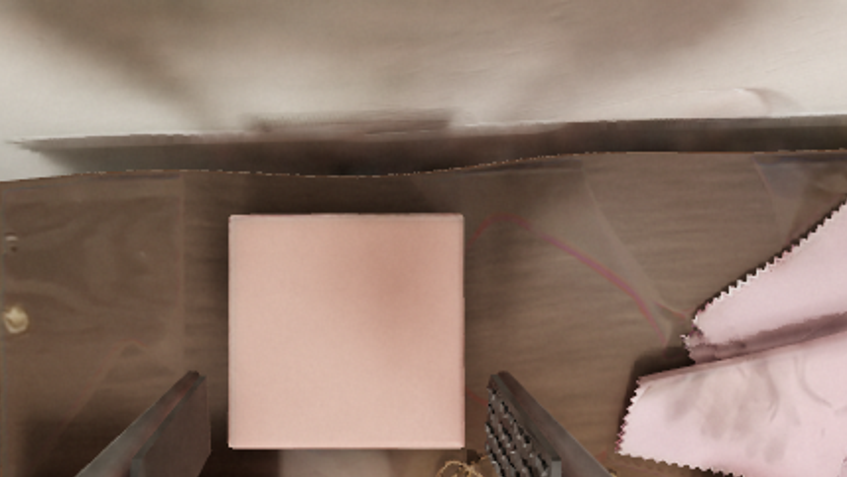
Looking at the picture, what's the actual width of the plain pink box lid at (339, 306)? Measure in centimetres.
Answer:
~7.3 cm
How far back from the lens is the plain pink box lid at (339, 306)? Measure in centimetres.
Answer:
~16.4 cm
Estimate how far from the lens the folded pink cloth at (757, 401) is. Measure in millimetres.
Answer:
~185 mm
